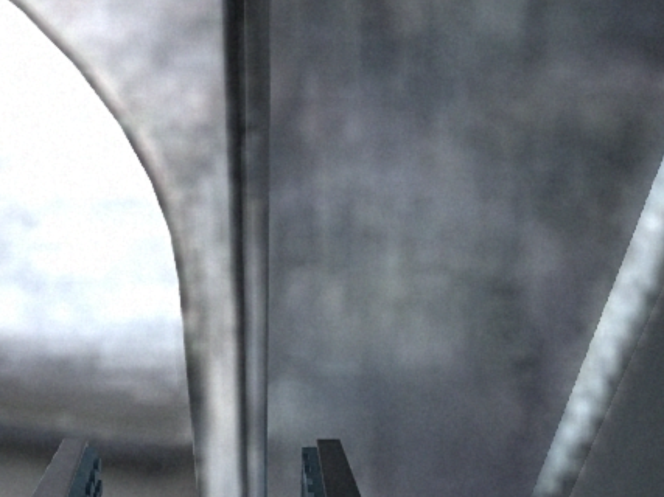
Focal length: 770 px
**Question:** Less than 30 centimeters between the lens and the spot at (44, 165)? Yes or no?
**Answer:** Yes

**Question:** What's the length of the vector from the spot at (622, 429) to the spot at (44, 165)?
**Answer:** 18.5 centimeters

**Question:** Camera distance of the spot at (192, 491)?
**Answer:** 26.9 centimeters

**Question:** Camera-wise, the spot at (122, 145) or the spot at (622, 429), which is closer?
**Answer:** The spot at (122, 145)

**Question:** Say whether the spot at (13, 441) is located less than 60 centimeters from the camera that shot this. Yes or no?
**Answer:** Yes

**Question:** What's the range from the camera to the spot at (109, 311)?
**Answer:** 24.2 centimeters

